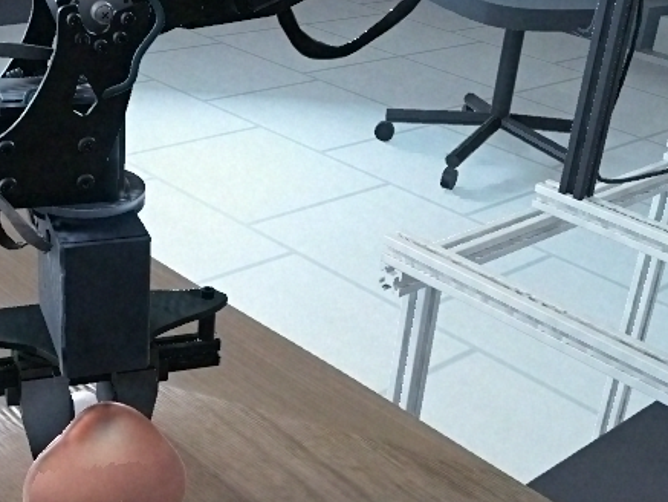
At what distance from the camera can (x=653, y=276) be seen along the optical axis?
104.8 cm

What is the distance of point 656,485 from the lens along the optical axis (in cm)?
92.7

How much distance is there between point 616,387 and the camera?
43.86 inches

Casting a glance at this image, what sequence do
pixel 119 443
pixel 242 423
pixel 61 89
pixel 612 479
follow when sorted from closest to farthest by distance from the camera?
pixel 61 89 → pixel 119 443 → pixel 242 423 → pixel 612 479

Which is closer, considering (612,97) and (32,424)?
(32,424)

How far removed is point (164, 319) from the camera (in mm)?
376

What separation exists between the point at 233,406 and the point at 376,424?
6.9 centimetres

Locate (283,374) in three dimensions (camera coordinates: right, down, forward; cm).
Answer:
(-2.6, 6.2, 55.0)

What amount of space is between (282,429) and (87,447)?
0.539ft

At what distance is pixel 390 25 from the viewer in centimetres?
35.6

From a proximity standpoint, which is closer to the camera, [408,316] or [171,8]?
[171,8]

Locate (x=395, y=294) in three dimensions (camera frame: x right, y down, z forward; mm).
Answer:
(42, 30, 744)

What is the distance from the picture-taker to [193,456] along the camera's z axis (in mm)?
479

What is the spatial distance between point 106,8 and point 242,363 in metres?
0.273

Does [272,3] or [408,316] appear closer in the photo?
[272,3]

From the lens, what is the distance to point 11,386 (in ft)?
1.212

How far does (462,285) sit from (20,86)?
42.2 cm

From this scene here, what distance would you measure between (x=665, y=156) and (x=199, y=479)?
68.0 cm

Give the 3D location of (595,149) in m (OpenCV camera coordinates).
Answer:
(0.196, -0.076, 0.824)

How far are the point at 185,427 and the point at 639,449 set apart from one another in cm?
59.2

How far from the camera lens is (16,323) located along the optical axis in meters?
0.364

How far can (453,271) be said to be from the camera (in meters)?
0.703

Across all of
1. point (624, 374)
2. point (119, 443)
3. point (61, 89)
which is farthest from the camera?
point (624, 374)
